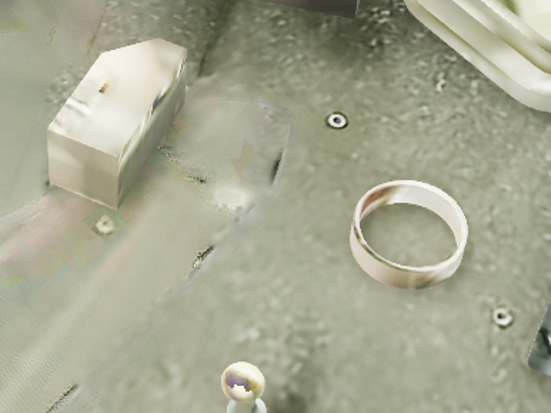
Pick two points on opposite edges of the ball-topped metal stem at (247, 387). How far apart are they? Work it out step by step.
True span ≈ 2.5 cm
Edges: (222, 390), (263, 386)
Apparent span = sqrt((263 - 222)^2 + (390 - 386)^2) = 41 px
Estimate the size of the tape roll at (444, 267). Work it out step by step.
True span ≈ 8.3 cm
Edges: (352, 225), (465, 244)
Apparent span = sqrt((465 - 352)^2 + (244 - 225)^2) = 115 px
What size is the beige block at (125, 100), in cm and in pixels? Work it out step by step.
True span ≈ 13.6 cm
Edges: (69, 190), (163, 40)
Apparent span = sqrt((163 - 69)^2 + (190 - 40)^2) = 177 px
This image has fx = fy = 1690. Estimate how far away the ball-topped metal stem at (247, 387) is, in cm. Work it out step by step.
Depth = focal length * true span / apparent span = 1690 * 2.5 / 41 = 103.0 cm
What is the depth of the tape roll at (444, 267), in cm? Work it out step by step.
Depth = focal length * true span / apparent span = 1690 * 8.3 / 115 = 122.0 cm
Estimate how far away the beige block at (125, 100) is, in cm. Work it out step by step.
Depth = focal length * true span / apparent span = 1690 * 13.6 / 177 = 129.9 cm
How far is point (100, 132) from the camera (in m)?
1.242
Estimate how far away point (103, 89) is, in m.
1.269
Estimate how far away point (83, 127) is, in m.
1.244
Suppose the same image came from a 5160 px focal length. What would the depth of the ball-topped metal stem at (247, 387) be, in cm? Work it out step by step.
Depth = focal length * true span / apparent span = 5160 * 2.5 / 41 = 314.6 cm
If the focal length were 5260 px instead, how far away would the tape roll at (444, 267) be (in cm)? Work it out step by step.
Depth = focal length * true span / apparent span = 5260 * 8.3 / 115 = 379.6 cm
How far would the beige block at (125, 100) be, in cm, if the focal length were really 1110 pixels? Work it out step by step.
Depth = focal length * true span / apparent span = 1110 * 13.6 / 177 = 85.3 cm
